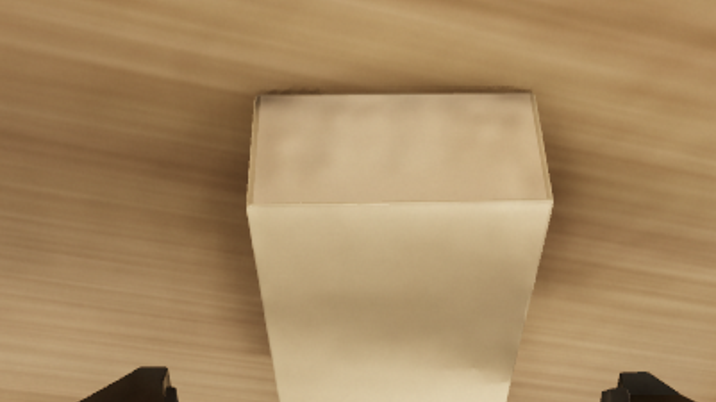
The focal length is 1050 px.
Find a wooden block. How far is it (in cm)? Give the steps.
Location: (361, 329)
Edge pixels: (257, 271), (537, 271)
Apparent span = 537 - 257 = 280 px
Real span: about 3.0 cm
Distance = focal length * real span / apparent span = 1050 * 3.0 / 280 = 11.2 cm
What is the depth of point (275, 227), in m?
0.104
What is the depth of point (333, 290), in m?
0.113
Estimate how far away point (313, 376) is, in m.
0.130
